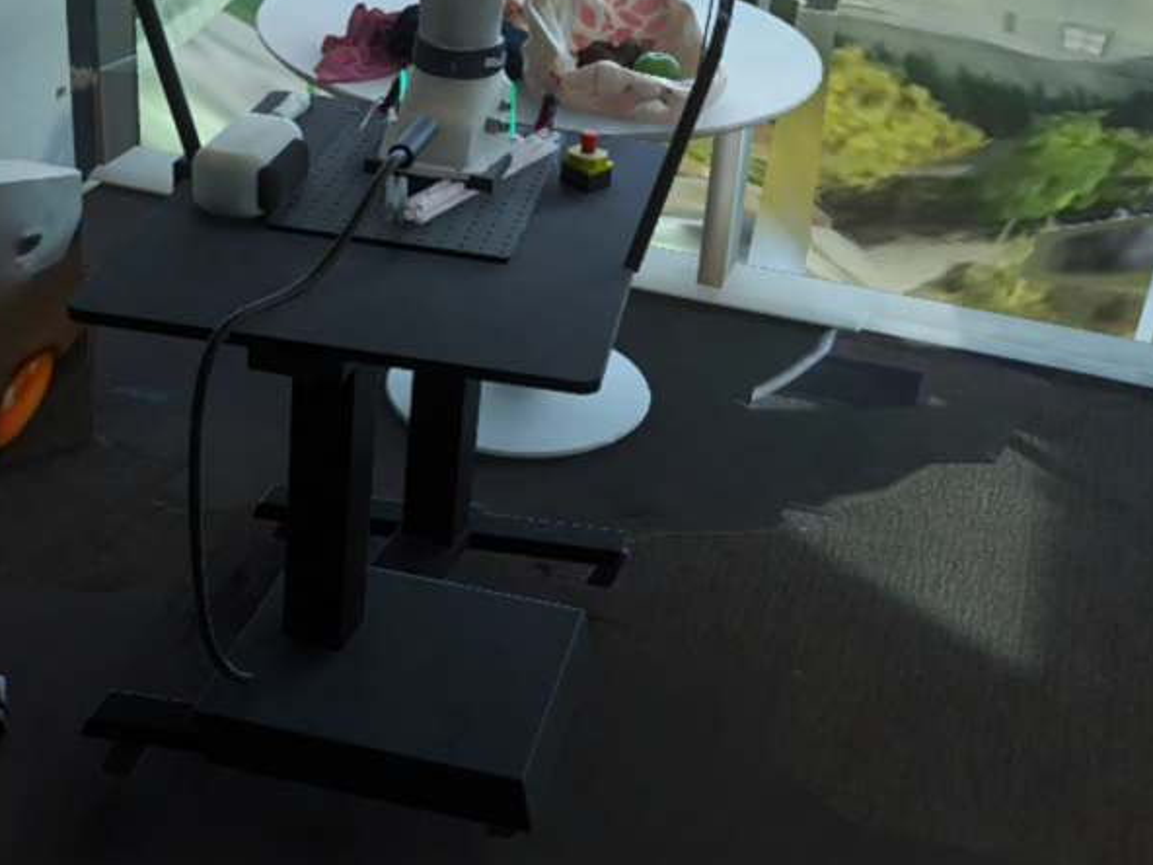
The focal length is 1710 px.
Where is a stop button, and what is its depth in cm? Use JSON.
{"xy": [589, 160], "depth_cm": 232.0}
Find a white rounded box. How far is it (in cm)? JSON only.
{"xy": [252, 154], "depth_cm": 210.6}
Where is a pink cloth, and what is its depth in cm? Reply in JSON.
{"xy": [351, 61], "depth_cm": 276.0}
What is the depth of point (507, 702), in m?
2.242
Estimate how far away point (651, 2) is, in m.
2.874
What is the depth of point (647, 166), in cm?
245.8
